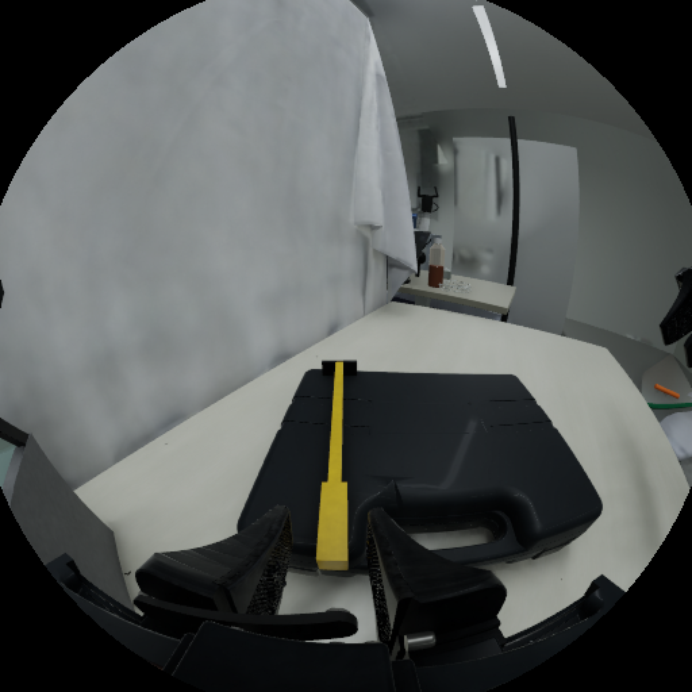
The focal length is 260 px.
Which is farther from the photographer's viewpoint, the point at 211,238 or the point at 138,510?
the point at 211,238

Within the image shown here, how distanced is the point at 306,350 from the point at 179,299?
263 millimetres

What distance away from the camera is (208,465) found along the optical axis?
224 millimetres

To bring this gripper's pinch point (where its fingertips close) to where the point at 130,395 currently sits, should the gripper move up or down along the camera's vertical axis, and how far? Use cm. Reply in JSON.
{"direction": "up", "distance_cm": 2.4}

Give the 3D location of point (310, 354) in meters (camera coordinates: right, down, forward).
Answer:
(-0.065, 0.016, 0.462)

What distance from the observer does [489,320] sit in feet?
2.09

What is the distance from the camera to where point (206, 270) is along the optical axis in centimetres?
27.6

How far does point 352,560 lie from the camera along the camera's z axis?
0.11 m

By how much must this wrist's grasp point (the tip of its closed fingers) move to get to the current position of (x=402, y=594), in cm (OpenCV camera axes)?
(1.9, -2.9, -6.1)

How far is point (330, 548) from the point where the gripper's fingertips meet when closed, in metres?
0.02

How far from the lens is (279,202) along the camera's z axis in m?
0.34

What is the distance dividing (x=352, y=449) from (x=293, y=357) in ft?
0.96

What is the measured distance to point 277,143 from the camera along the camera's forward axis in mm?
299

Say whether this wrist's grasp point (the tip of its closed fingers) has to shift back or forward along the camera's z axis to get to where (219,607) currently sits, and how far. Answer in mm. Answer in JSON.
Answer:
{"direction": "back", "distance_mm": 67}

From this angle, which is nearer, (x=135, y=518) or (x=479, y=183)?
(x=135, y=518)

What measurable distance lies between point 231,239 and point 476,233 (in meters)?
1.70

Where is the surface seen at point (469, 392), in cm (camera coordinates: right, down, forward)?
(12.9, 4.9, 24.4)

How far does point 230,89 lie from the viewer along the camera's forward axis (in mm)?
196

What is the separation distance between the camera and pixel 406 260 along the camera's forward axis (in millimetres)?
611

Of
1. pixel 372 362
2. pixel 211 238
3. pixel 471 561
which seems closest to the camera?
pixel 471 561

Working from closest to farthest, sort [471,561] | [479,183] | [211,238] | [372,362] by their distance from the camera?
[471,561] → [211,238] → [372,362] → [479,183]

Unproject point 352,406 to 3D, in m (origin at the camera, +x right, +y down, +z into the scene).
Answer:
(0.006, 0.056, 0.234)

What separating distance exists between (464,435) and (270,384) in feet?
0.92

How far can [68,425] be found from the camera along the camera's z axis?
0.14m

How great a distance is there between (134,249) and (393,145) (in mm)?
605

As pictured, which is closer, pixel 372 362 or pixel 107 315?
pixel 107 315

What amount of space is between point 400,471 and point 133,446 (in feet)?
1.00
